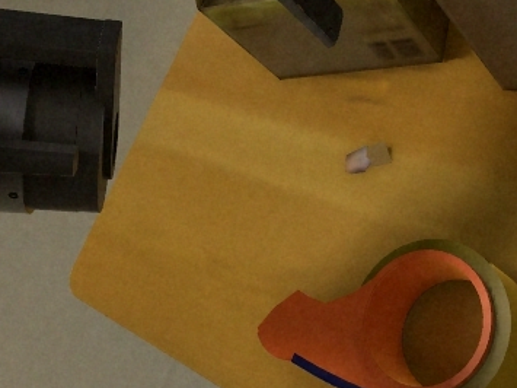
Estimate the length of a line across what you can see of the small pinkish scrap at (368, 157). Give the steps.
Real span ≈ 3.4 cm
Edge pixels: (345, 165), (387, 151)
Span in the image = sqrt((387 - 345)^2 + (165 - 151)^2) = 44 px
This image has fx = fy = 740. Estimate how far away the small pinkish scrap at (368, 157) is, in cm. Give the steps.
Distance from the camera = focal length * real span / span in the image = 740 * 3.4 / 44 = 57.2 cm
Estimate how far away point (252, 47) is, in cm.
56.8
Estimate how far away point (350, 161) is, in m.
0.533
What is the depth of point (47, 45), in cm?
27.8
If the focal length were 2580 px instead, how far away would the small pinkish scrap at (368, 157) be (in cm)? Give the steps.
Distance from the camera = focal length * real span / span in the image = 2580 * 3.4 / 44 = 199.4 cm
